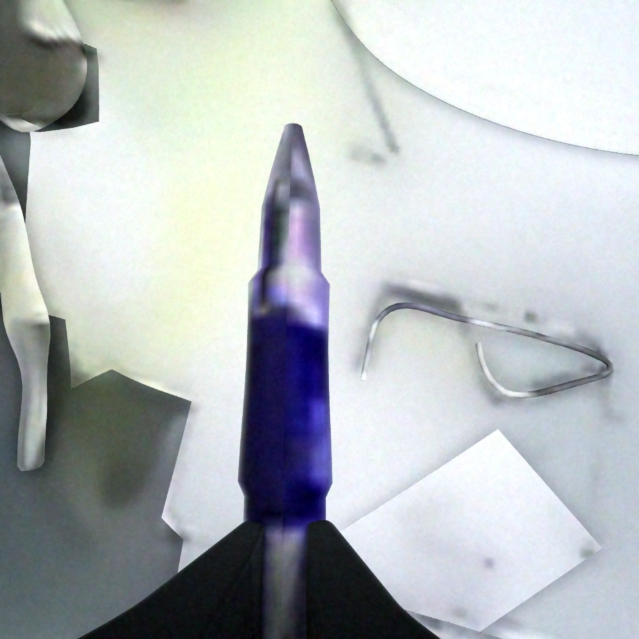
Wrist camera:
Q1. Tell me the distance from the viewpoint to the spot at pixel (82, 414). I need it in metres. Roughly is fine.
A1. 0.24

Q2. Find the distance between the white paper @ (508, 523) and the camera. I need it in metres. Roughly is fine.
A2. 0.23

Q3. Does the wavy off-white strip @ (32, 350) lie farther from the camera than the spot at pixel (383, 618)?
A3. yes

